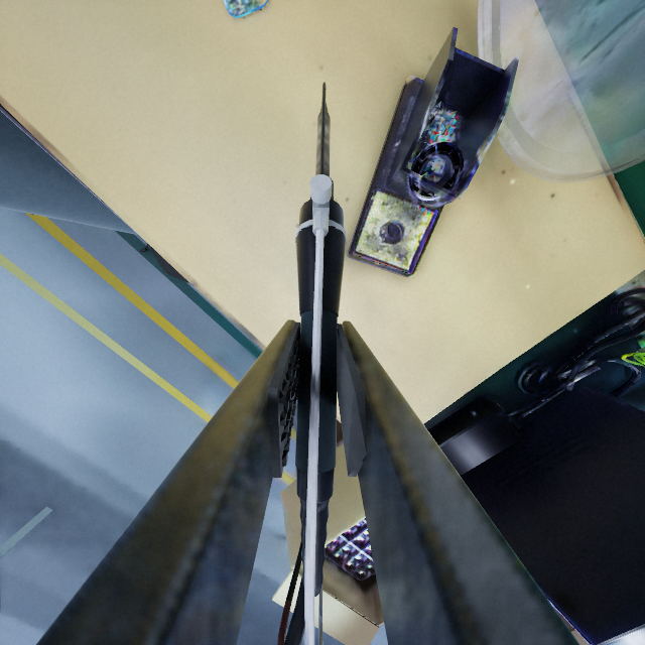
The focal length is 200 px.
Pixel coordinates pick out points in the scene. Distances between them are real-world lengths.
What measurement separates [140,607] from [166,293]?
114.9cm

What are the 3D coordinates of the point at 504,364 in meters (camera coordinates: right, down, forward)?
(0.220, 0.051, 0.242)

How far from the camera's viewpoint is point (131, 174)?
0.189 meters

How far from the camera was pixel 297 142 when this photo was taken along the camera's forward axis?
18.4 centimetres

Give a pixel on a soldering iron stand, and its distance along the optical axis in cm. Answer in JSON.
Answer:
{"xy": [473, 76], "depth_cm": 14.3}

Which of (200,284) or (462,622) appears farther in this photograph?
(200,284)

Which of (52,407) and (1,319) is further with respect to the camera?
(52,407)

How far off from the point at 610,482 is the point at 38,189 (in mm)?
815

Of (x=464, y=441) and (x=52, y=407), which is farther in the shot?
(x=52, y=407)

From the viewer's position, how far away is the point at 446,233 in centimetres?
20.5

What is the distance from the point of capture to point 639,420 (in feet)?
0.680

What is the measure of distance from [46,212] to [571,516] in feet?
2.744

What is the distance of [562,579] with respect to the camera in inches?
6.90

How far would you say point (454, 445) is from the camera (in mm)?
245

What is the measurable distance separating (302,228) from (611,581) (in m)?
0.353

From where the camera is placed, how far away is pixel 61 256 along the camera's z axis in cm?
87.0

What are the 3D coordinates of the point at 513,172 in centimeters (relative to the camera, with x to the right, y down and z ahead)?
(18.3, -14.3, 19.2)

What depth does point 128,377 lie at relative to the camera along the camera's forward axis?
1.016 metres
